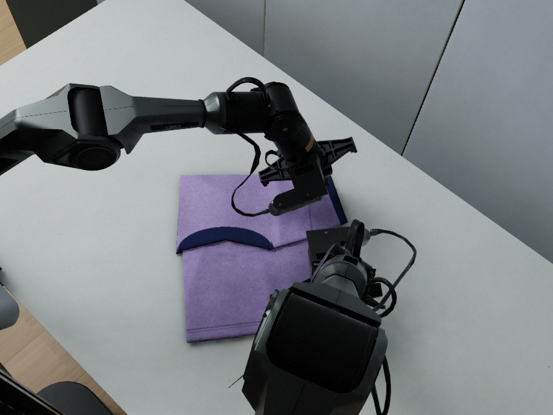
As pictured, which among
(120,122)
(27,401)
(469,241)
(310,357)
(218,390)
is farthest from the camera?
(469,241)

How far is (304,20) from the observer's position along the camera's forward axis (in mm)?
1236

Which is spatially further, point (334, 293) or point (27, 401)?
point (27, 401)

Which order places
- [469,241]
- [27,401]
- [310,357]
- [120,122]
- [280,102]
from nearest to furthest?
[310,357], [27,401], [120,122], [280,102], [469,241]

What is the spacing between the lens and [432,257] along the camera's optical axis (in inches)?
39.13

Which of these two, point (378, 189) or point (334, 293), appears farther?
point (378, 189)

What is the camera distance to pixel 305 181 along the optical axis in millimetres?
886

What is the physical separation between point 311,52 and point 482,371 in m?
0.750

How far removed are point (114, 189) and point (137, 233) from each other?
100 mm

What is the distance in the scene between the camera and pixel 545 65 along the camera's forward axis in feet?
2.955

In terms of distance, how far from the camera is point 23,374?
1.607m

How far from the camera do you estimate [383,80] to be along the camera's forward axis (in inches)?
47.61

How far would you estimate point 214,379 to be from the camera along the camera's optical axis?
0.881 m

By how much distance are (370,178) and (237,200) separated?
246 millimetres

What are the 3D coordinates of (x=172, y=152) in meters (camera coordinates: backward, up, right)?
(-1.078, 0.101, -0.188)

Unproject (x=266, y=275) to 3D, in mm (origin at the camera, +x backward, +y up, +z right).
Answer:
(-959, -110, -17)

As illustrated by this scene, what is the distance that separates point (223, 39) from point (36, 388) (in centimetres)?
105.1

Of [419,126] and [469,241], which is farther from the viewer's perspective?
[419,126]

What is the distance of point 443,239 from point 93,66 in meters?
0.747

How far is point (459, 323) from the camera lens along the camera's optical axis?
0.937 m

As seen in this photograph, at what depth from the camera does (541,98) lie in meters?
0.941

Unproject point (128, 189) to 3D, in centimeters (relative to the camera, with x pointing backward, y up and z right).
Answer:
(-103.6, 3.2, -25.9)

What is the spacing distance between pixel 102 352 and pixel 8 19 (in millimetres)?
1799
